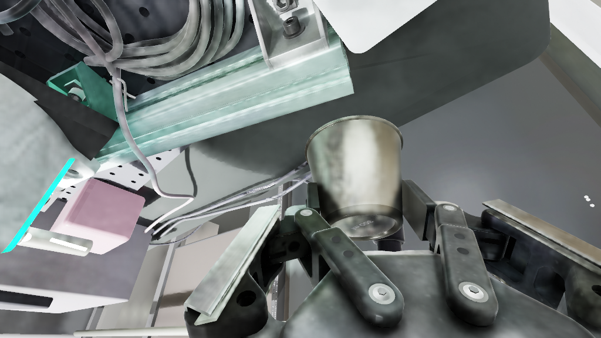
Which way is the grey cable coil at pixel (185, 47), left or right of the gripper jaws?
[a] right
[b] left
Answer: [b]
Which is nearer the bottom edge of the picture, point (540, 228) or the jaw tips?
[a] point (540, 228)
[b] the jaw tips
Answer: [a]
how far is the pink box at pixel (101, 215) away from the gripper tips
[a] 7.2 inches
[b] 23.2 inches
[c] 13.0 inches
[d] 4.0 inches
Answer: [c]
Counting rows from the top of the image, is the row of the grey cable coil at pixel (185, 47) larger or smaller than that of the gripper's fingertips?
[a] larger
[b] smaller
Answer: [b]
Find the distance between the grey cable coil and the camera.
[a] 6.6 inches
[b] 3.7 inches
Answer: [a]
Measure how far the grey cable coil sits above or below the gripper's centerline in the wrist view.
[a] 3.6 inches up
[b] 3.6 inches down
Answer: [a]
